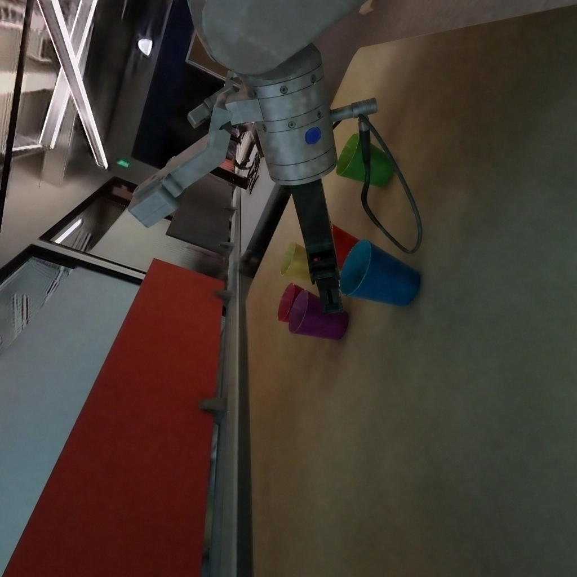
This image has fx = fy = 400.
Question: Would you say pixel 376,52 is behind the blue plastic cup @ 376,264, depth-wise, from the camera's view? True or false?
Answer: True

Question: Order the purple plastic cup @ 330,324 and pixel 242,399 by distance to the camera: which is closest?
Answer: purple plastic cup @ 330,324

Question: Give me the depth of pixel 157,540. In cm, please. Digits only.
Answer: 71.2

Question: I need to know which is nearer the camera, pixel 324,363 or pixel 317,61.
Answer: pixel 317,61

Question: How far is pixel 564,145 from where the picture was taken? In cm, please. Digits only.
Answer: 36.0

